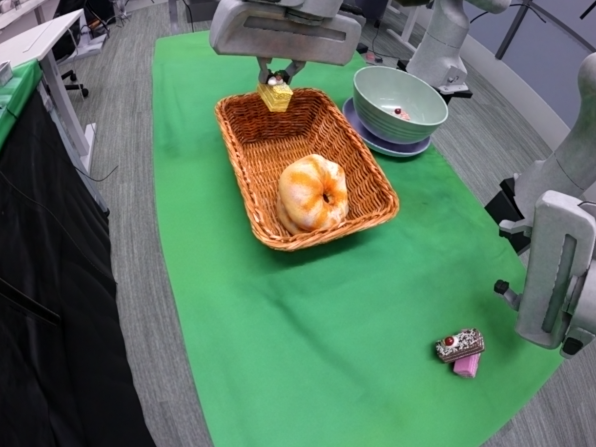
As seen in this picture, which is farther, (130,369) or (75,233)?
(130,369)

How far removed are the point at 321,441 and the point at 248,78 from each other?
0.723 metres

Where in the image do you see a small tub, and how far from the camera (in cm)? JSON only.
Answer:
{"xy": [3, 69], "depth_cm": 42.2}

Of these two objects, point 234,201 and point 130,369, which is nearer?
point 234,201

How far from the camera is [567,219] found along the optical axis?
20.5cm

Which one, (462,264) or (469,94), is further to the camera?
(469,94)

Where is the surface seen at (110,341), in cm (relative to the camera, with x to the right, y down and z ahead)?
(-60.9, 38.0, 78.0)

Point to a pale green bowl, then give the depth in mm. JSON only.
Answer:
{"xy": [402, 94], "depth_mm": 603}

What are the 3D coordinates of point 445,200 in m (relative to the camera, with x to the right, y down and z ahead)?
(0.283, -0.044, 0.522)

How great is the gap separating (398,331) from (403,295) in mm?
56

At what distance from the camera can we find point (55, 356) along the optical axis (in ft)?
1.476

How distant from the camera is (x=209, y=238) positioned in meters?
0.419

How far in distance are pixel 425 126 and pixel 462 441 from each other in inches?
20.08

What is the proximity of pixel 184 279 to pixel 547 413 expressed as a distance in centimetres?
170.2

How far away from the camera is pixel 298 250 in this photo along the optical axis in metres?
0.428

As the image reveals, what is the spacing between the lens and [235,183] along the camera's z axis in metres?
0.477

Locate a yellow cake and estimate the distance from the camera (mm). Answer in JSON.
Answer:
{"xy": [281, 97], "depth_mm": 369}

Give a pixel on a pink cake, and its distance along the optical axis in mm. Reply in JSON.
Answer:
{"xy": [469, 368], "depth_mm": 320}

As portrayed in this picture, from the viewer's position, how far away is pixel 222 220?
1.437ft

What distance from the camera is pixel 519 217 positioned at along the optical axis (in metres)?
0.538

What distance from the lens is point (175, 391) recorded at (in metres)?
0.858
